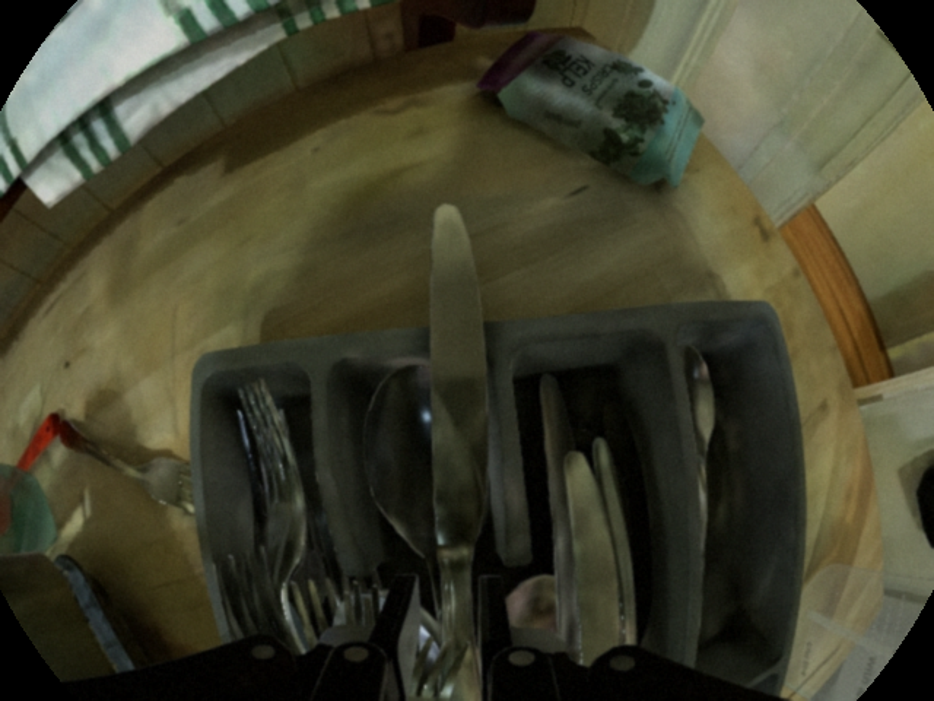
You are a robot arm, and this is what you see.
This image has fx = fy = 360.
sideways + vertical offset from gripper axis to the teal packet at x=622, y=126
Right 3.5 in, then up 8.0 in
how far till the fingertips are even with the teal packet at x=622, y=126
1.5 in
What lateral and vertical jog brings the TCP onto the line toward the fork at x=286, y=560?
Left 2.5 in, then up 0.0 in
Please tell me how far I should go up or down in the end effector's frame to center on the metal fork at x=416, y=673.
Down 1.6 in
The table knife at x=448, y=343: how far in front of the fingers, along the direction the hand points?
0.4 in
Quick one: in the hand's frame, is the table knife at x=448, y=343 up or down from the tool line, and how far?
Up 3.2 in
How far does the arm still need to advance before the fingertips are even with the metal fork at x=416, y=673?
0.3 in
